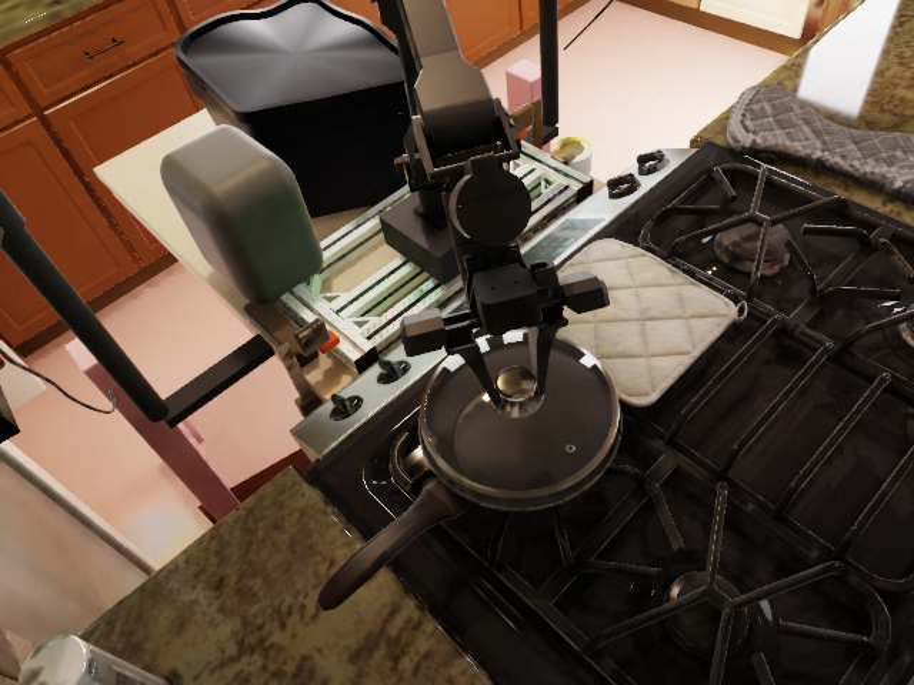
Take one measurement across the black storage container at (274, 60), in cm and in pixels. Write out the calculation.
Physical size: about 32.6 cm
Opposite edges: (191, 76), (392, 38)
Apparent size = sqrt((392 - 191)^2 + (76 - 38)^2) = 205 px
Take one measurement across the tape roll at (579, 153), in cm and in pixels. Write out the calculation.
Physical size: about 7.4 cm
Opposite edges: (555, 142), (592, 161)
Apparent size = sqrt((592 - 555)^2 + (161 - 142)^2) = 42 px
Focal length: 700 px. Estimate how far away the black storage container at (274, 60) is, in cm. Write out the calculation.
Depth = focal length * physical size / apparent size = 700 * 32.6 / 205 = 111.3 cm
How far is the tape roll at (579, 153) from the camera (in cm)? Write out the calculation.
Depth = focal length * physical size / apparent size = 700 * 7.4 / 42 = 123.3 cm
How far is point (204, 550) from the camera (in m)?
0.756
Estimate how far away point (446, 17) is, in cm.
62.0
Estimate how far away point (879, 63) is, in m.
1.157
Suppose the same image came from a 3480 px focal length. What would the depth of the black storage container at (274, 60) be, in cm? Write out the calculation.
Depth = focal length * physical size / apparent size = 3480 * 32.6 / 205 = 553.4 cm
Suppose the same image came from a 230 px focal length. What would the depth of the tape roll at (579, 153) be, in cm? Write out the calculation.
Depth = focal length * physical size / apparent size = 230 * 7.4 / 42 = 40.5 cm
